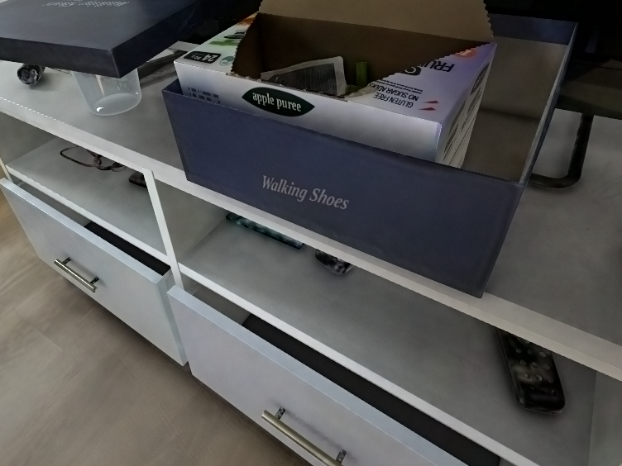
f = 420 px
* **deeper of the point at (37, 78) and the dark blue box lid at pixel (47, 19):** The point at (37, 78)
* **deeper of the point at (6, 30) and the point at (12, 7):** The point at (12, 7)
* **deeper of the point at (248, 0) and the point at (528, 5):** The point at (248, 0)
* **deeper of the point at (296, 434) and the point at (137, 134):** The point at (296, 434)
